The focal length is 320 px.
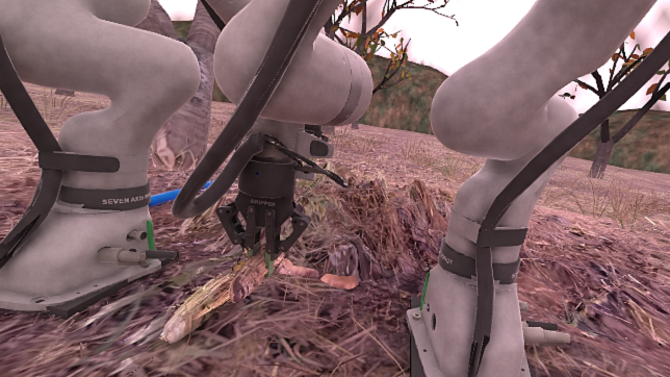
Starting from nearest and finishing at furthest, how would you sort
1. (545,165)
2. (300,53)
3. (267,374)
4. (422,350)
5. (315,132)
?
(300,53), (545,165), (267,374), (422,350), (315,132)

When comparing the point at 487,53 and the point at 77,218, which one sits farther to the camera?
the point at 77,218

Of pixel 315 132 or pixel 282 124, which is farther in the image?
pixel 315 132

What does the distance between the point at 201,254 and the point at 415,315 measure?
0.44 meters

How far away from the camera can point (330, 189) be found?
978 millimetres

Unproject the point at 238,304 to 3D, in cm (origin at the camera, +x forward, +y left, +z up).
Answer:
(52.6, 14.0, -18.4)

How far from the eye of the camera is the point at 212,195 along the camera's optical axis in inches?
15.38

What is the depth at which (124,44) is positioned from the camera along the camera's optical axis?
521 millimetres

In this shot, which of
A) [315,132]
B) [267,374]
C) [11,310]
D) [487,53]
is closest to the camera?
[487,53]

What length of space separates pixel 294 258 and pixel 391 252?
0.794 ft

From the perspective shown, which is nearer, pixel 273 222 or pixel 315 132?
pixel 273 222

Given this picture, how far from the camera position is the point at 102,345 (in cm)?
43.3

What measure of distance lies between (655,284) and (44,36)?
1.27m

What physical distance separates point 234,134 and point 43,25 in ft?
1.33

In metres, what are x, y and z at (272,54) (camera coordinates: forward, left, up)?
(0.248, 0.041, 0.098)

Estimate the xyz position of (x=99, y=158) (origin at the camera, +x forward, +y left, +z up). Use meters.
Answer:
(0.537, 0.336, 0.041)

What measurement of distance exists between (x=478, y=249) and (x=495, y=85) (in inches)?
8.03

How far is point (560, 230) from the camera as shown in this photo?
3.706 ft

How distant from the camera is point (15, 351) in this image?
1.340ft

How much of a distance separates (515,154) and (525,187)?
75mm

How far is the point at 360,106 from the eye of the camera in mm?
377

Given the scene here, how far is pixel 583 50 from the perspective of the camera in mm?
308

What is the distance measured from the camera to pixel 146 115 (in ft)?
1.81
